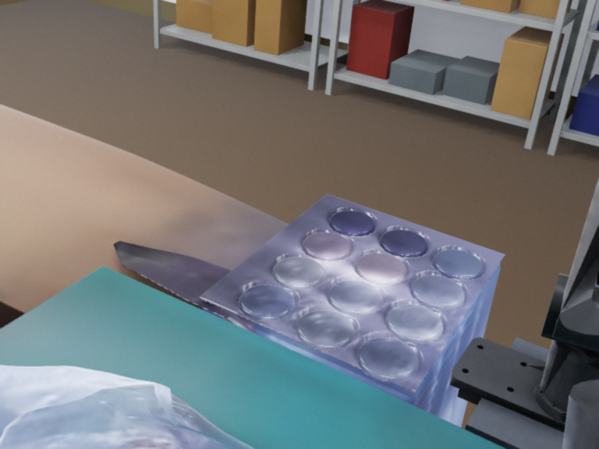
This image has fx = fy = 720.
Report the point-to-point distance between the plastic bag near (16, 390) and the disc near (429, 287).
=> approximately 47.2 cm
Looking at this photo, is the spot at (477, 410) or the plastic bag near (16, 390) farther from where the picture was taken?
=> the spot at (477, 410)
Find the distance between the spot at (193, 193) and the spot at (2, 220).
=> approximately 27.2 cm
